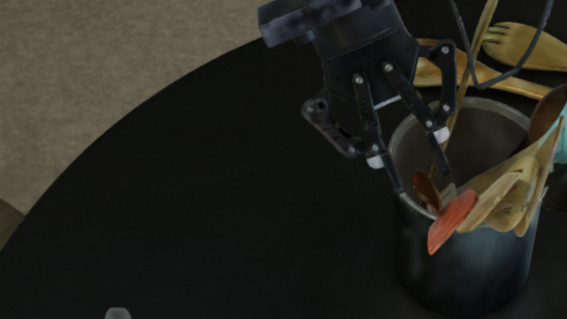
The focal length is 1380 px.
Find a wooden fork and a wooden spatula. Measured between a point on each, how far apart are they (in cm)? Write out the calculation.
Wooden fork: pixel (563, 59), depth ≈ 148.1 cm
Wooden spatula: pixel (478, 215), depth ≈ 102.7 cm
Difference across the image ≈ 19.2 cm
Depth difference = 148.1 − 102.7 = 45.4 cm
Total distance = √(difference across the image² + depth difference²) = √(19.2² + 45.4²) = 49.3 cm
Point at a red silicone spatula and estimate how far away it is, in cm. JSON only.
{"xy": [456, 210], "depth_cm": 111.0}
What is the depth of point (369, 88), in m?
1.118
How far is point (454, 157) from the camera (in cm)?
131.4
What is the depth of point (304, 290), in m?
1.314
